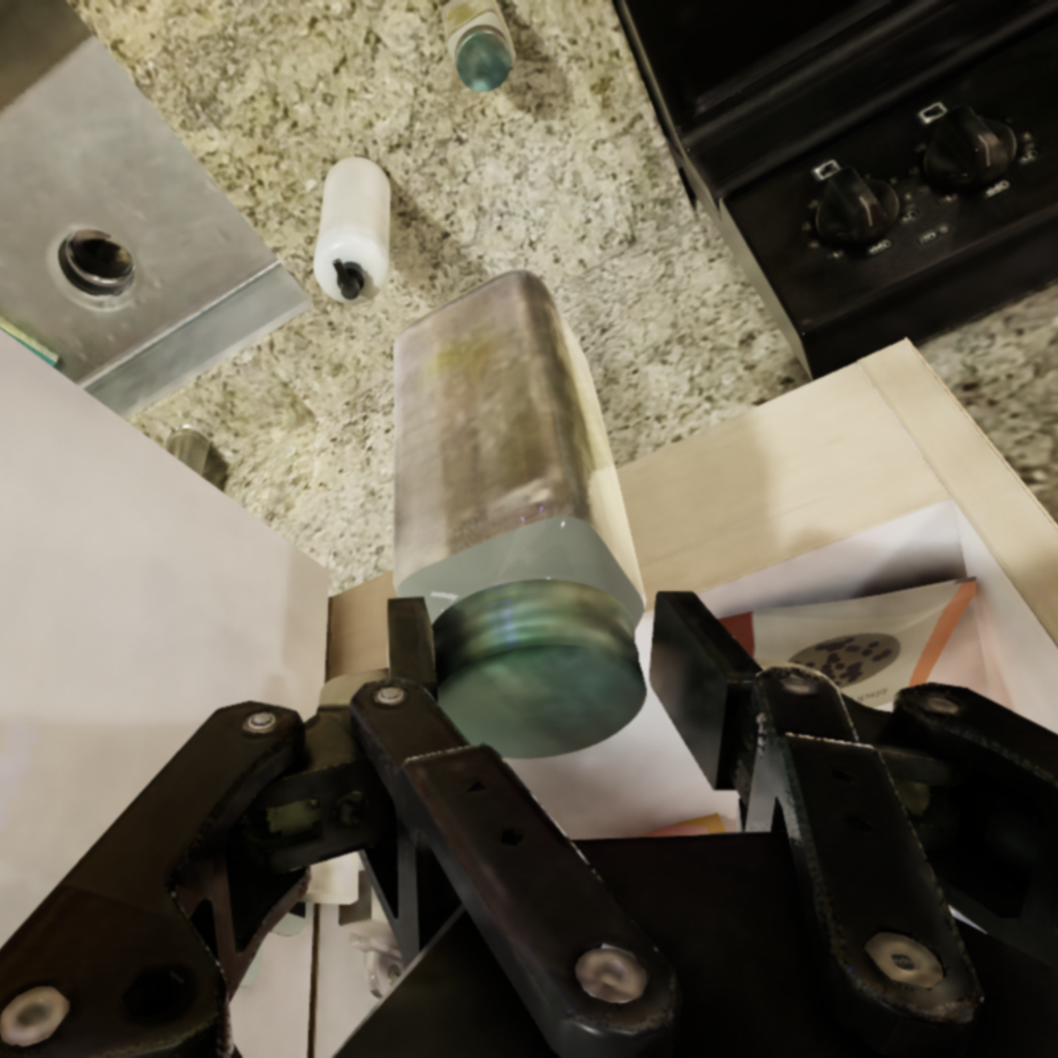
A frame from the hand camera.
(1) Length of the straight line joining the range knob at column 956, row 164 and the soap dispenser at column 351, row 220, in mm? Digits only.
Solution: 438
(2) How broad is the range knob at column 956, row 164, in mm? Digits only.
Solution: 50
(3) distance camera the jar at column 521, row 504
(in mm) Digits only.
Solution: 164
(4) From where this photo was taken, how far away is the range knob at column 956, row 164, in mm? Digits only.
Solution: 539
